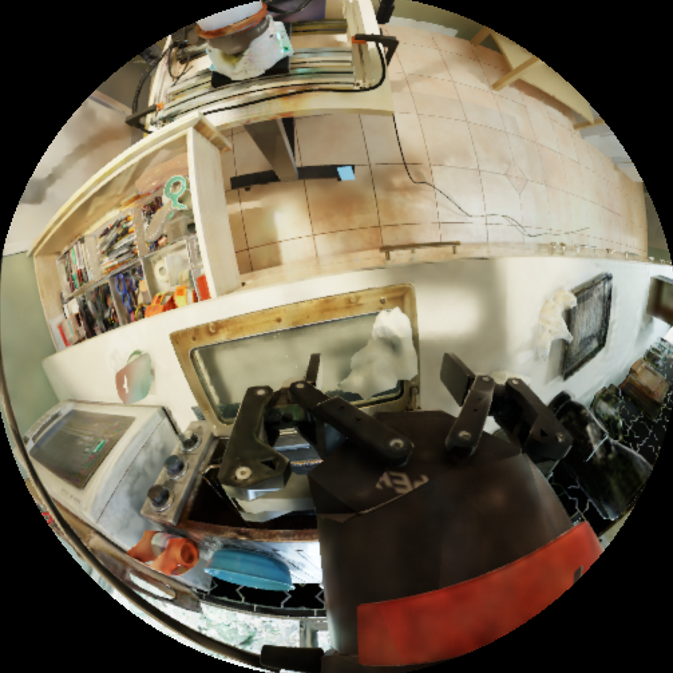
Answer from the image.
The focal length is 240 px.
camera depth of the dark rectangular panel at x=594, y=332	39.3cm.
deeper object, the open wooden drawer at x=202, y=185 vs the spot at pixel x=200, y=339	The open wooden drawer at x=202, y=185.
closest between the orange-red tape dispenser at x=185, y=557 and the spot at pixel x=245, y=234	The orange-red tape dispenser at x=185, y=557.
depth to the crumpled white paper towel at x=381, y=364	28.1cm.
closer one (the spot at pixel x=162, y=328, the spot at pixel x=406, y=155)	The spot at pixel x=162, y=328.
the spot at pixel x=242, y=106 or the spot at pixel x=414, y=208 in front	The spot at pixel x=242, y=106.
